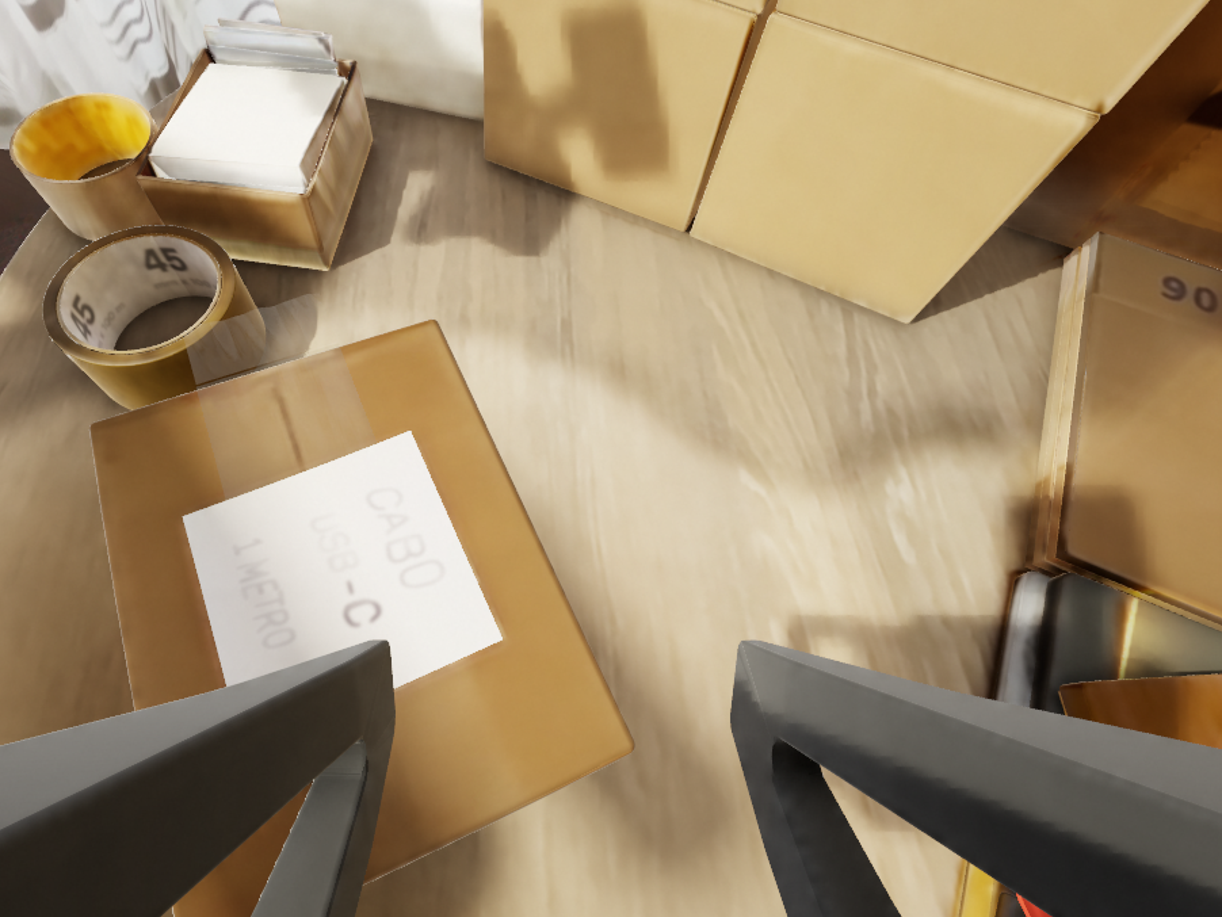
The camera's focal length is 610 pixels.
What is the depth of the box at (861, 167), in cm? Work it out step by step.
Physical size ≈ 14.6 cm
Edges: (731, 120), (1005, 220)
Apparent size = √((1005 − 731)² + (220 − 120)²) = 292 px
Depth = focal length × physical size ÷ apparent size = 610 × 14.6 ÷ 292 = 30.5 cm
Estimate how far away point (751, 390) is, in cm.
35.1
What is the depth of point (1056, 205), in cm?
38.7
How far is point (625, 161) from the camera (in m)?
0.38
